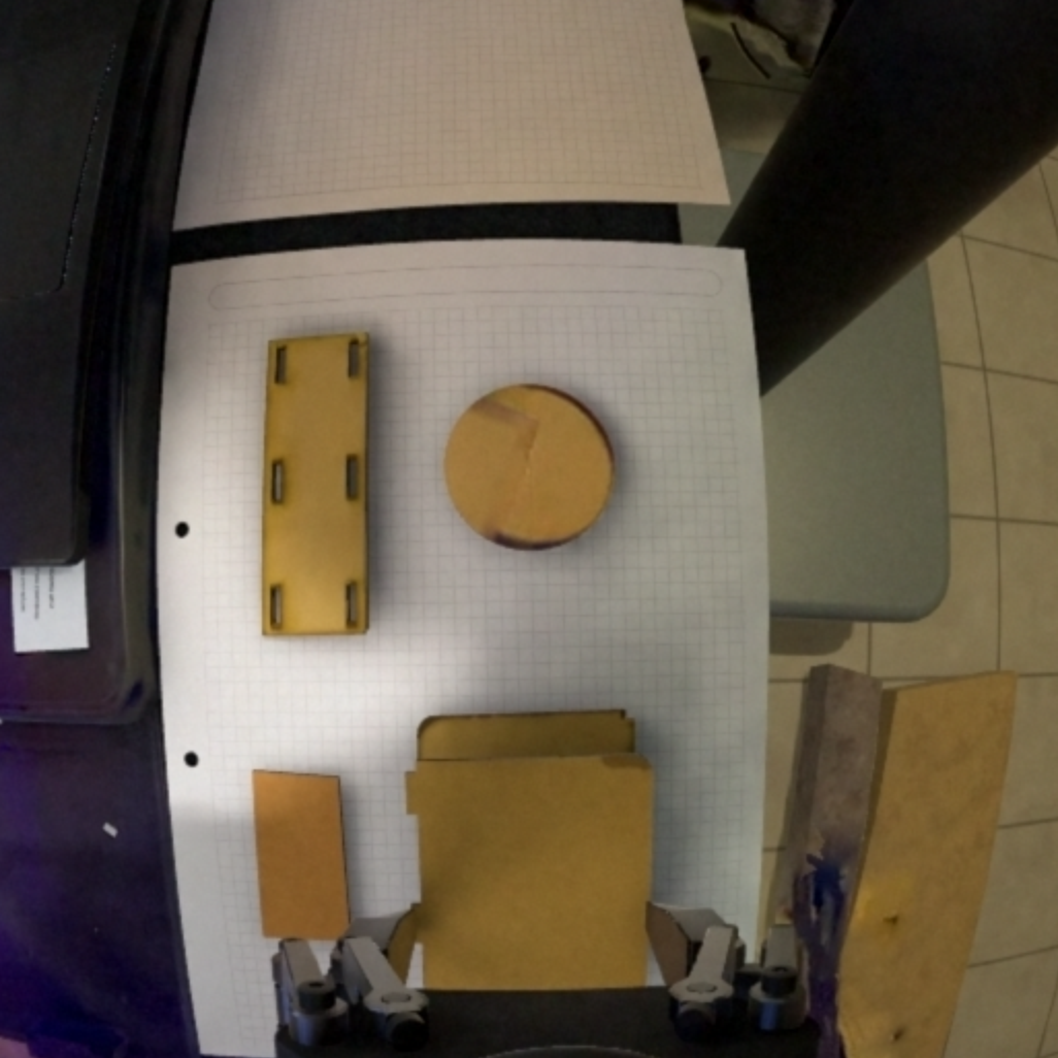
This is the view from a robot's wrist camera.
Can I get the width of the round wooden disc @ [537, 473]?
About 5.6cm.
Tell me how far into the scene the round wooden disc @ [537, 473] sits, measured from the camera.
The depth is 24.7cm.
